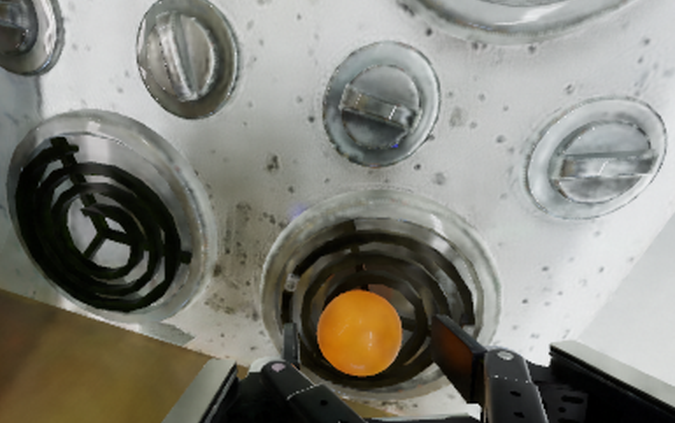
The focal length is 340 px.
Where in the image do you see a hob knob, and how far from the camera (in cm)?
(377, 88), 16.3 cm

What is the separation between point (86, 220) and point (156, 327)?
0.085 meters

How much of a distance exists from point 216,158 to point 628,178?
0.618 feet

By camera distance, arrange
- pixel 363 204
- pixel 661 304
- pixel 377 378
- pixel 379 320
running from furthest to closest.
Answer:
pixel 661 304
pixel 377 378
pixel 363 204
pixel 379 320

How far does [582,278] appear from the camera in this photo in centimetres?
19.3

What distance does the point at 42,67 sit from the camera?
17.2 centimetres

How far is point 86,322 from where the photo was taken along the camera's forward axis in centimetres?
21.3

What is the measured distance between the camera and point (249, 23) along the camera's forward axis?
0.169 m

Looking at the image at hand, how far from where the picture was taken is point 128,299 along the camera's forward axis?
203 millimetres

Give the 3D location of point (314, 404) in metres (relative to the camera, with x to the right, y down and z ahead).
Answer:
(-0.007, 0.051, 0.082)

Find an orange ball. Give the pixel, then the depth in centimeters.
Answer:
(349, 325), 15.3 centimeters

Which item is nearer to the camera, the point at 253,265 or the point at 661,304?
the point at 253,265

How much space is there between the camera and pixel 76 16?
0.559 ft

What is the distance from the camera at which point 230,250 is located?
19.8 cm

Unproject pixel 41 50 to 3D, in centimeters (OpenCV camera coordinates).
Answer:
(-15.5, -8.0, 16.9)

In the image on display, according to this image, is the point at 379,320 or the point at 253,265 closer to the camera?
the point at 379,320

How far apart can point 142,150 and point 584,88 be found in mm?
205

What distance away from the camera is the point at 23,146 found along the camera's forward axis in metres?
0.176

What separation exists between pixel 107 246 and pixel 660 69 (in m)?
0.282
